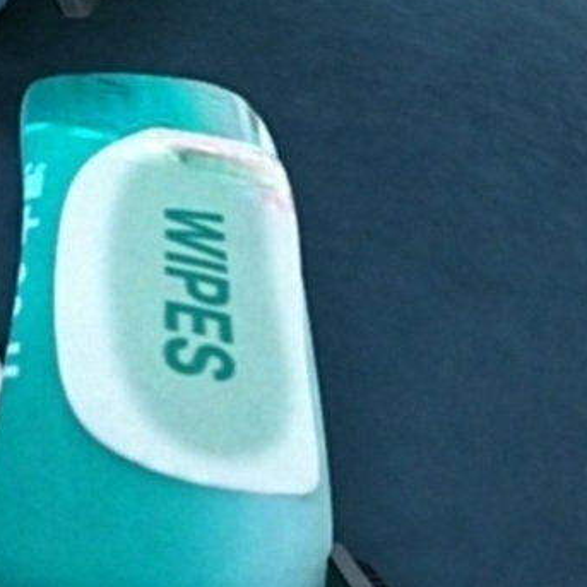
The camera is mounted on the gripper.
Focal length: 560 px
**Question:** What is the distance between the camera and the spot at (113, 276)? I need it in centimeters. No need to be exact. Spell it out.
**Answer:** thirteen centimetres

**Question:** what is distance of the spot at (93, 320) to the camera
I need it in centimeters. No need to be exact. Spell it out.
**Answer:** twelve centimetres

**Question:** Measure the spot at (113, 276) to the spot at (137, 113), straight line. I need it in centimeters. No need to be exact. Spell it out.
**Answer:** seven centimetres

**Question:** The spot at (160, 247) is how far from the camera? I need it in centimeters. No need to be exact. Spell it out.
**Answer:** fourteen centimetres

